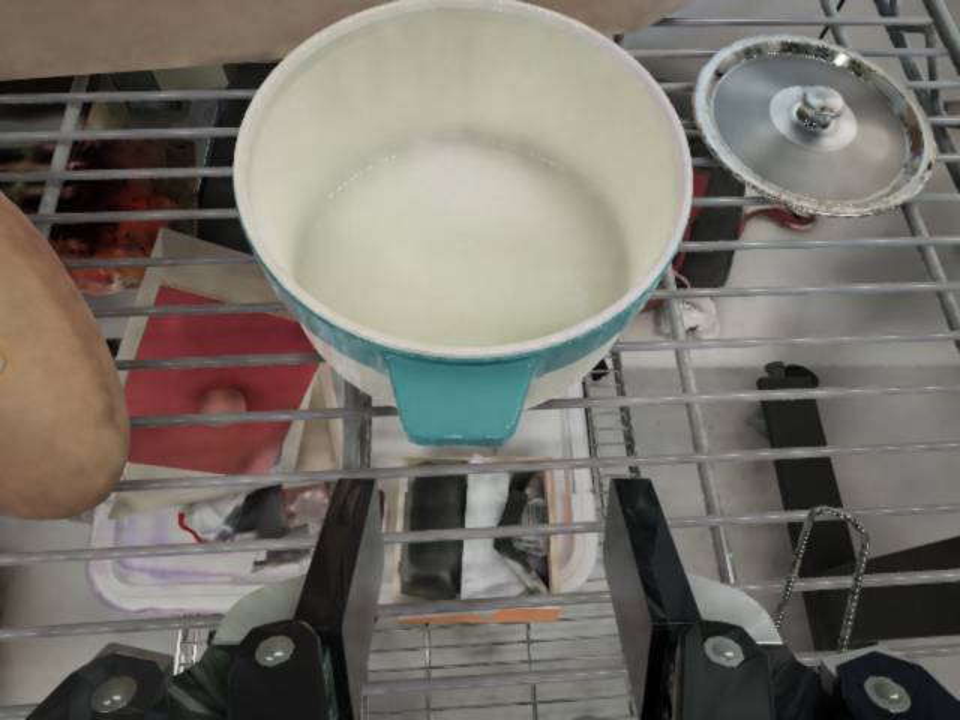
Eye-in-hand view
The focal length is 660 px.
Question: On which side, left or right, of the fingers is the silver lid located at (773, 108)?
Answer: Right

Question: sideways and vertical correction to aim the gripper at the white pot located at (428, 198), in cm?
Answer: Left 2.2 centimetres, up 3.6 centimetres

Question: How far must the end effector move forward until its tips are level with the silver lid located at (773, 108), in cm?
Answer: 17.8 centimetres

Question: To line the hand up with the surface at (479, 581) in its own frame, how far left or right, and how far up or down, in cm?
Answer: Left 0.3 centimetres, down 29.0 centimetres

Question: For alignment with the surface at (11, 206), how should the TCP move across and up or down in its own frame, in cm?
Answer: Left 14.2 centimetres, up 4.4 centimetres

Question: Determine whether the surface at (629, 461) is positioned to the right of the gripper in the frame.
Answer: Yes

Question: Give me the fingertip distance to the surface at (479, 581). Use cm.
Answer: 40.7 centimetres

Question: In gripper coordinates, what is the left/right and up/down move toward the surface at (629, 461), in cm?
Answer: Right 4.4 centimetres, down 3.2 centimetres

